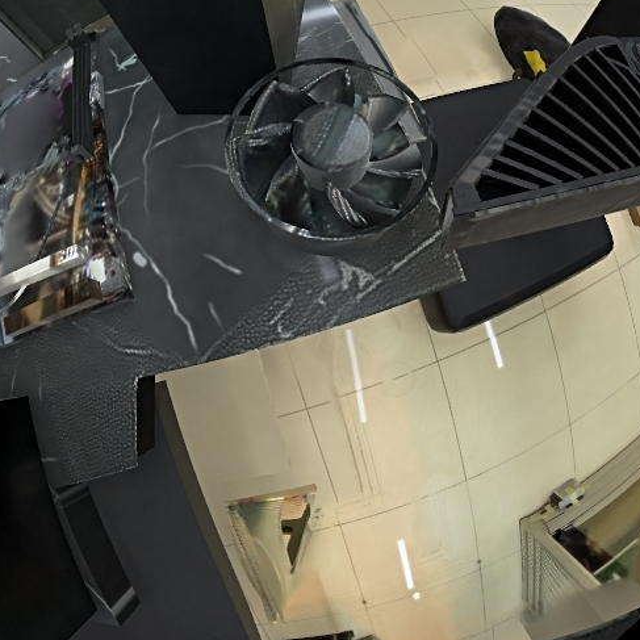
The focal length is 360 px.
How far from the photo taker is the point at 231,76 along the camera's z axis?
0.162 metres

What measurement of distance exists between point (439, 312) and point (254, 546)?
66.0 cm

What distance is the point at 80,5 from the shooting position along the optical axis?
0.176 meters

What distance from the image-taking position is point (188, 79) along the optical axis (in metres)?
0.164

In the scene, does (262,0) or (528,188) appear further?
(262,0)

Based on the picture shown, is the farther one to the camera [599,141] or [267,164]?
[267,164]

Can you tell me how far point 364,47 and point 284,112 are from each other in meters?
0.583

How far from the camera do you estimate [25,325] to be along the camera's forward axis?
0.186 m

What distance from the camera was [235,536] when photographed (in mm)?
665

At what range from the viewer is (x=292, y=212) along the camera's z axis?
0.505ft

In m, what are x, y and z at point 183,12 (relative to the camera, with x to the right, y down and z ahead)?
(-0.058, -0.136, 0.109)

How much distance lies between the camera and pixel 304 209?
0.158 meters

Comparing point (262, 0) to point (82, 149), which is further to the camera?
point (82, 149)

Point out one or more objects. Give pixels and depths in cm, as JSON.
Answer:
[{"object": "motherboard", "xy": [61, 120], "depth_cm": 19.9}, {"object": "black cooling fan", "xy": [300, 157], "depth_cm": 14.2}]

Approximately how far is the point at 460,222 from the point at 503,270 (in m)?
0.828

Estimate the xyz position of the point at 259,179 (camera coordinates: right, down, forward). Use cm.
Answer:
(-2.8, -6.7, 16.0)

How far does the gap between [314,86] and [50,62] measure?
0.912ft

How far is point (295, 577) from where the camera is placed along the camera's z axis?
0.748 meters
